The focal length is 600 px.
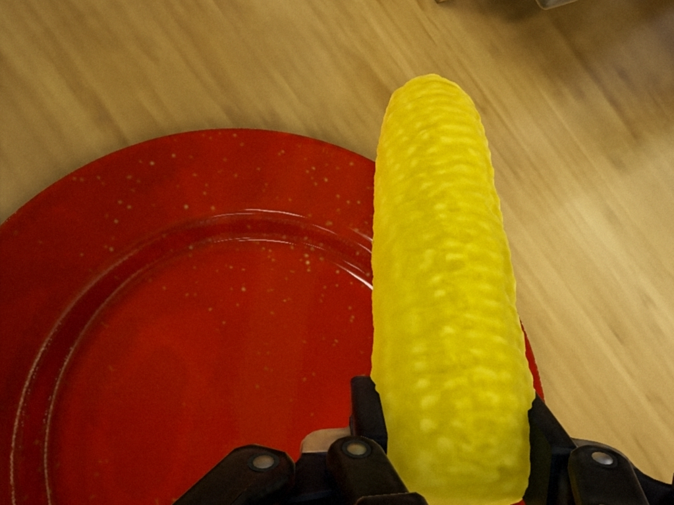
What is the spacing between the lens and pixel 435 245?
0.540 feet

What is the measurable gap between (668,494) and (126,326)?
0.198m

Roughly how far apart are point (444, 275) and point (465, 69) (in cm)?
22.6

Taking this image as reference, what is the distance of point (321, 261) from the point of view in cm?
28.3

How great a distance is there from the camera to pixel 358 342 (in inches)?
10.99

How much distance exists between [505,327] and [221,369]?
0.138 metres

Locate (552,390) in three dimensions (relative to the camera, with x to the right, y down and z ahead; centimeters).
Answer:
(11.2, 7.2, 31.4)

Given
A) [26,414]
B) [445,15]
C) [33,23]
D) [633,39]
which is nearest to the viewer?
[26,414]

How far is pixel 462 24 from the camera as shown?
0.359m

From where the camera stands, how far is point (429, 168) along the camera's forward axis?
0.596ft

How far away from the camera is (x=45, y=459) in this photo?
0.725 ft

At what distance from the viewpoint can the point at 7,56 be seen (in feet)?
0.844

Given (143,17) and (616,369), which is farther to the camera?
(616,369)

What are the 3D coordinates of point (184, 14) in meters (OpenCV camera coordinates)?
(-0.075, -0.116, 0.293)

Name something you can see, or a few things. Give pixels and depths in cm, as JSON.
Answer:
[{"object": "yellow corn", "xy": [430, 388], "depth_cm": 14.3}]

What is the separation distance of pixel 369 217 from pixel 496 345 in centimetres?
13.9

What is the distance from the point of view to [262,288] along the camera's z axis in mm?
270

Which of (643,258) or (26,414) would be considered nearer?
(26,414)
